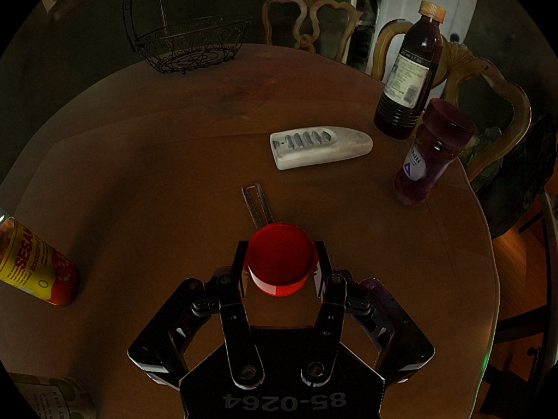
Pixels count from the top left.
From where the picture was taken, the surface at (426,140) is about 15.1 cm away.
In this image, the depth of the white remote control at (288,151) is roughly 23.2 cm.
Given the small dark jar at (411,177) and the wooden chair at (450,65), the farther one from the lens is the wooden chair.
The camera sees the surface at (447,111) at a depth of 13.3 cm.
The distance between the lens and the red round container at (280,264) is 14.7 cm.
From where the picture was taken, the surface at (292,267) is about 14.6 cm away.
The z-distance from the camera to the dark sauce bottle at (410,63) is 19.5 cm.
